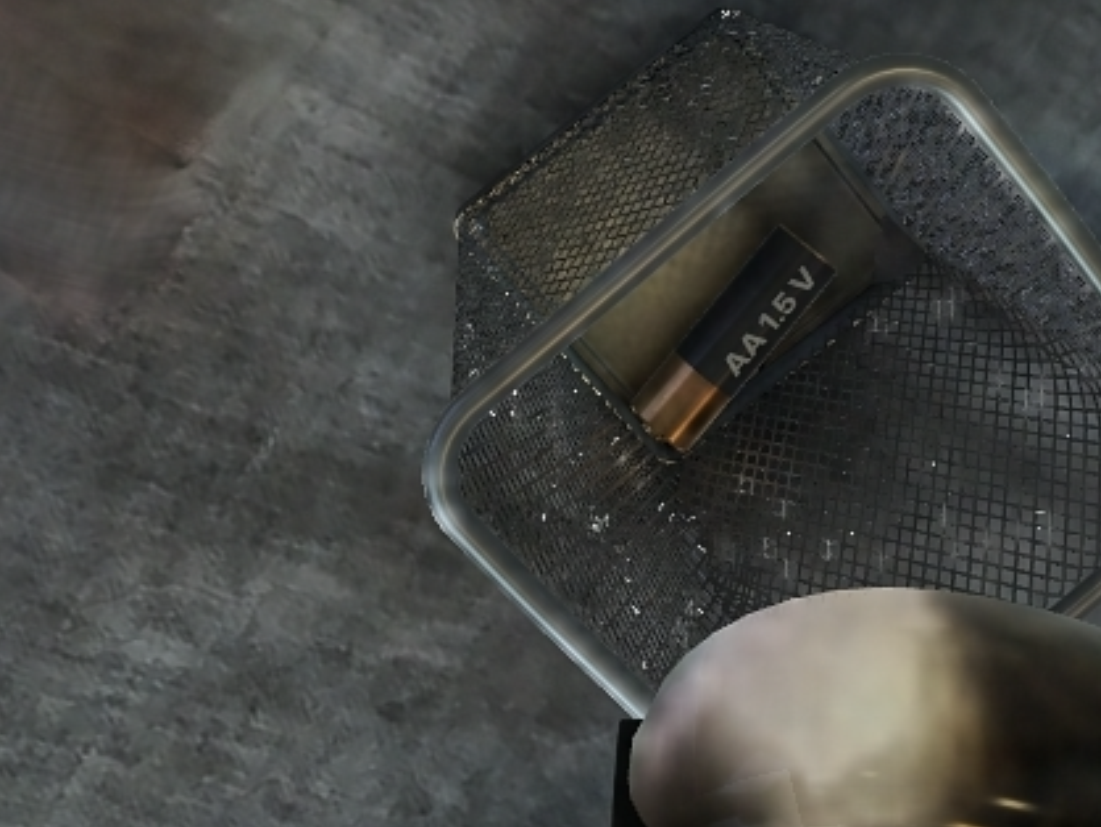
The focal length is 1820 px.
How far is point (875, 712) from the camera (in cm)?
12.9
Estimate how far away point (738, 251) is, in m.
0.364
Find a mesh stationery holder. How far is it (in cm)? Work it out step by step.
Position in the image: (686, 227)
Edges: (521, 609), (1057, 187)
Span in the image = sqrt((1057 - 521)^2 + (609 - 187)^2) = 682 px
Real span ≈ 9.9 cm
Depth = focal length * real span / span in the image = 1820 * 9.9 / 682 = 26.4 cm
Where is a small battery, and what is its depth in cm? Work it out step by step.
Position in the image: (733, 346)
Edges: (650, 436), (808, 247)
Span in the image = sqrt((808 - 650)^2 + (436 - 247)^2) = 246 px
Real span ≈ 4.9 cm
Depth = focal length * real span / span in the image = 1820 * 4.9 / 246 = 36.3 cm
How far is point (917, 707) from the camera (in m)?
0.129
